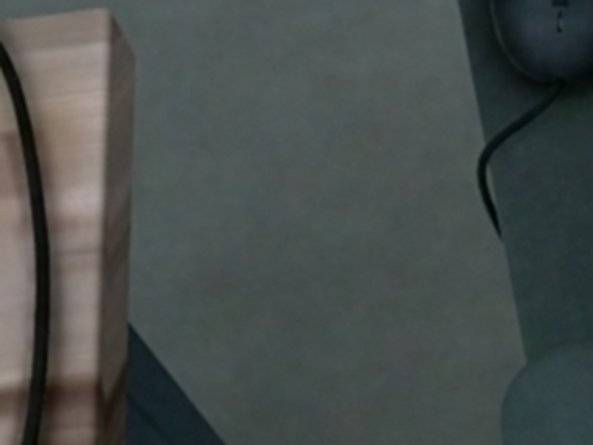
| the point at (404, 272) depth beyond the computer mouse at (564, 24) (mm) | 982 |
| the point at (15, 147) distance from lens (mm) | 696 |
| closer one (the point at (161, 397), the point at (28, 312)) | point at (28, 312) |
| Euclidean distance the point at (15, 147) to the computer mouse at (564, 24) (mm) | 271 |
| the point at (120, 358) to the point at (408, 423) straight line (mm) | 821 |
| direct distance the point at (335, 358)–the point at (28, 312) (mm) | 867 |
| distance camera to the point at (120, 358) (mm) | 674 |
